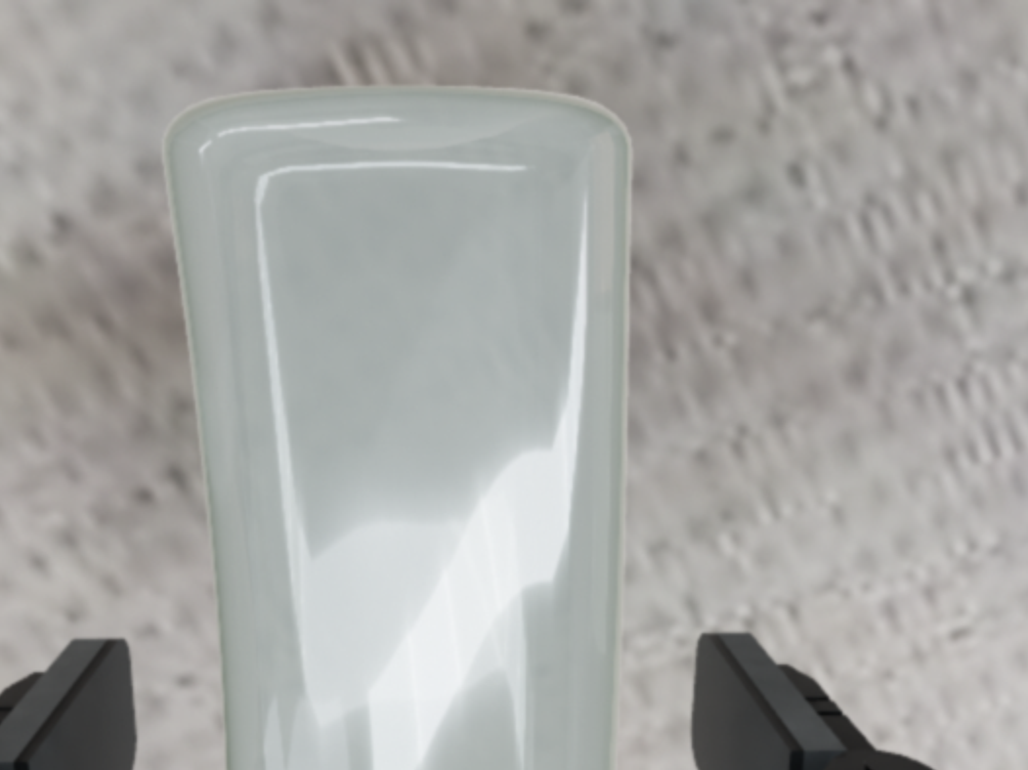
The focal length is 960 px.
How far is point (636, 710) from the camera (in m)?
0.190
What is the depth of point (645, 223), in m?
0.168
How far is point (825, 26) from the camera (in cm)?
16.2
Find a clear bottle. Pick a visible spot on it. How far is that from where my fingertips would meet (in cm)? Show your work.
Where the fingertips would meet: at (416, 676), depth: about 15.2 cm
Clear bottle: at (473, 233), depth: about 10.8 cm
Forward = object depth - fingertip depth = 10.8 - 15.2 = -4.4 cm
Right of the fingertips: about 0.8 cm
Down from the fingertips: about -5.9 cm
Distance = sqrt(forward^2 + right^2 + down^2) = sqrt((-4.4)^2 + 0.8^2 + (-5.9)^2) = 7.4 cm
